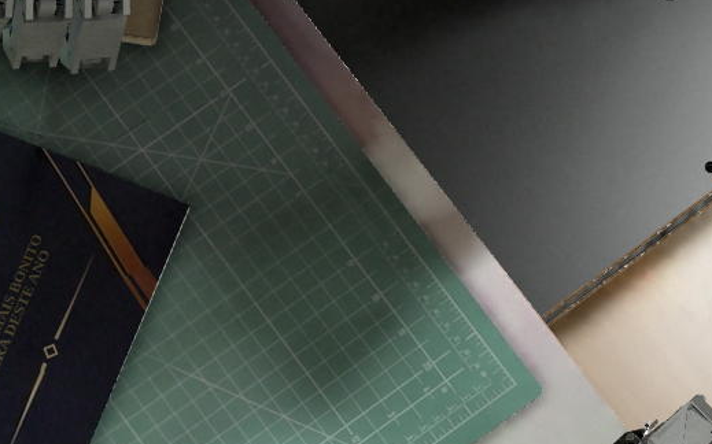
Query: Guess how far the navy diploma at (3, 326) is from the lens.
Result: Roughly 1.46 meters.
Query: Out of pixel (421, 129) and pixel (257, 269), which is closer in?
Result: Pixel (257, 269) is the nearer one.
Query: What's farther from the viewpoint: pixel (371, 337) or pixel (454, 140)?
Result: Pixel (454, 140) sits farther back.
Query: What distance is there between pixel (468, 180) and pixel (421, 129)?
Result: About 0.06 meters.
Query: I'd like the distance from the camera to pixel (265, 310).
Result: 1.48 meters, roughly.
